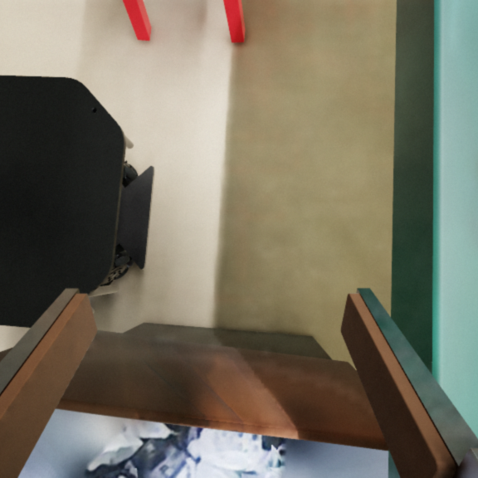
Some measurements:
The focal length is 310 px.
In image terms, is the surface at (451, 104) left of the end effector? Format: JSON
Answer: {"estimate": false}
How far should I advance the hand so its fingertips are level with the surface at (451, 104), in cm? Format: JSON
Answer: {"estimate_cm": 10.6}
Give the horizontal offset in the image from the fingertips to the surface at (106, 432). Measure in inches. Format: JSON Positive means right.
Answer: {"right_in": -5.2}
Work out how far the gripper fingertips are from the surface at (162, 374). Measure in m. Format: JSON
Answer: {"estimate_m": 0.365}
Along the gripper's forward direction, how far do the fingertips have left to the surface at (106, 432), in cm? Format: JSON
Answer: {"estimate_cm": 12.5}
